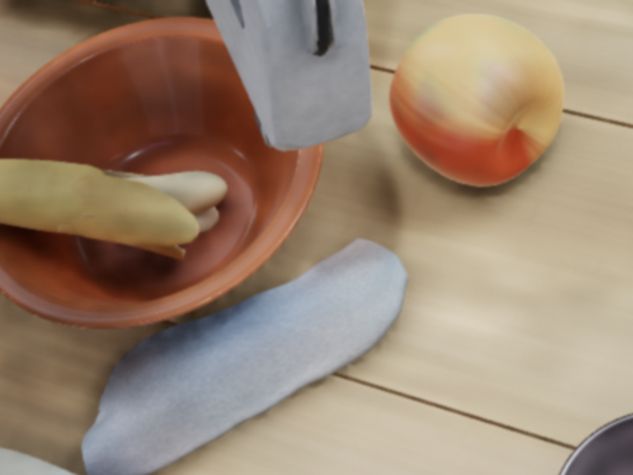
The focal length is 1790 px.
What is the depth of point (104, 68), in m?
0.822
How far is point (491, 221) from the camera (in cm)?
77.2
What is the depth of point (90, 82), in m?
0.823
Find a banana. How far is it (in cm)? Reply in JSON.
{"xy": [192, 198], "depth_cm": 79.3}
